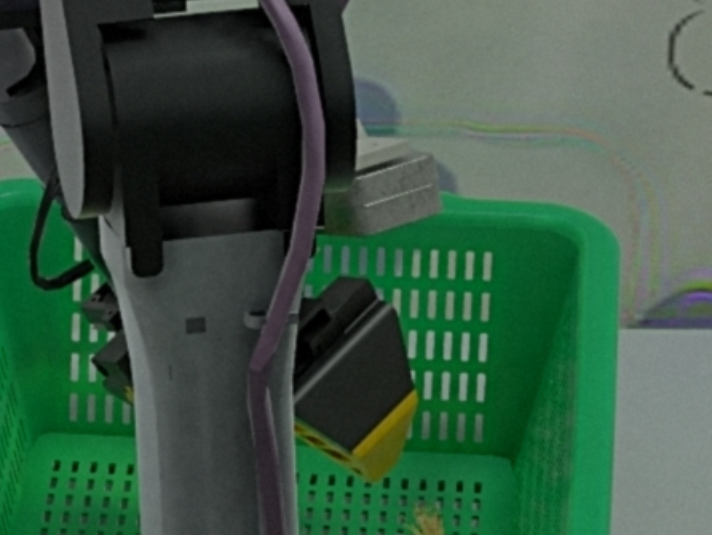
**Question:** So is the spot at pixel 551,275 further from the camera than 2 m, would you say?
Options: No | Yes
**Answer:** Yes

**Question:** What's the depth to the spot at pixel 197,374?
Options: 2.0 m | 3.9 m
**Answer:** 2.0 m

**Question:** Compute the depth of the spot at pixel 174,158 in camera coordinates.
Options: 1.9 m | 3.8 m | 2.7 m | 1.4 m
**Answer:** 1.9 m

